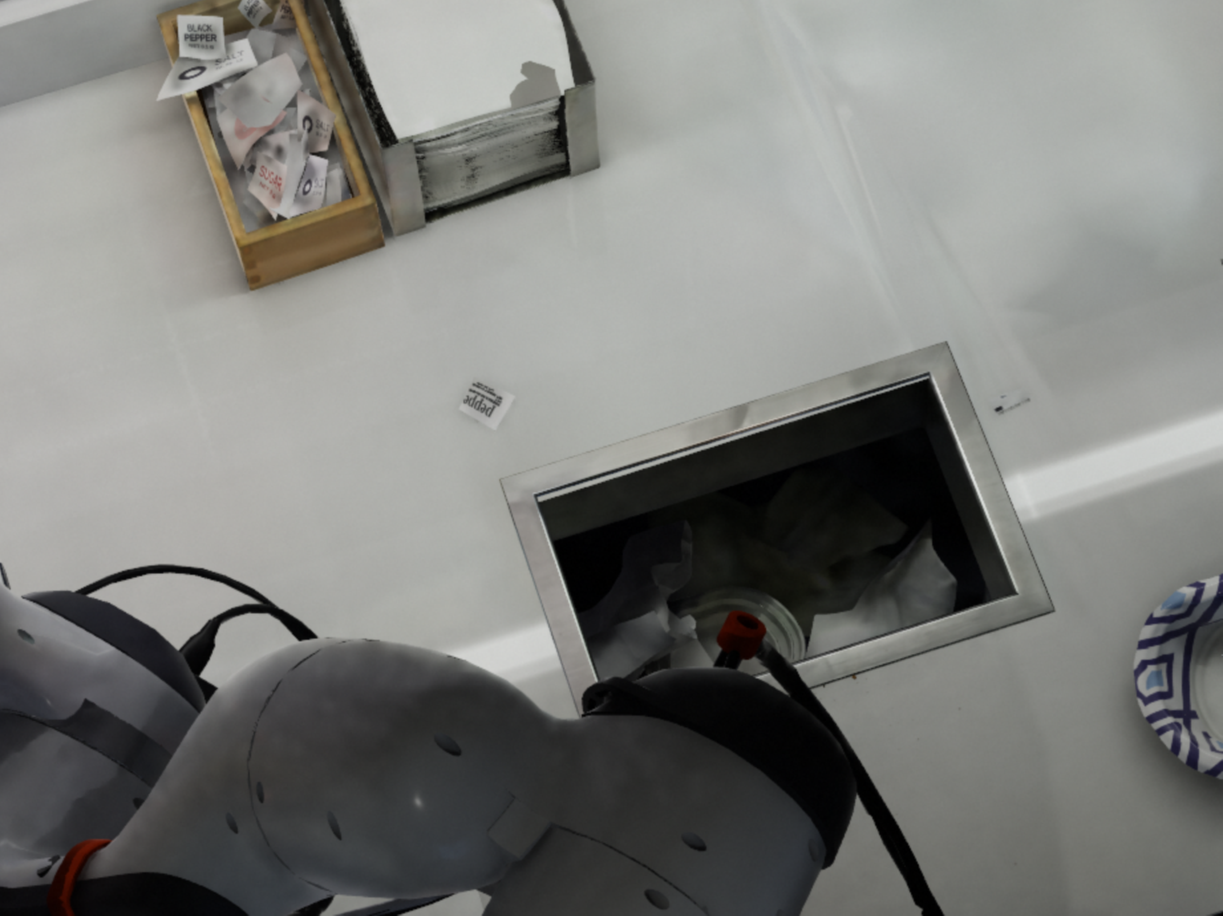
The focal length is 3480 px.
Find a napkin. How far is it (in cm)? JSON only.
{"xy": [490, 3], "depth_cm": 213.9}
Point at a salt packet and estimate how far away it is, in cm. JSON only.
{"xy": [195, 73], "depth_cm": 217.8}
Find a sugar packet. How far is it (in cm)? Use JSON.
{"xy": [264, 173], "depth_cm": 215.5}
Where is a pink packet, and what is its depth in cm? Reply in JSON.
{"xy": [227, 121], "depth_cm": 217.6}
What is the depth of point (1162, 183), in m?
2.185
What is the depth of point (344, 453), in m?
2.135
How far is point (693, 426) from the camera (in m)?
2.129
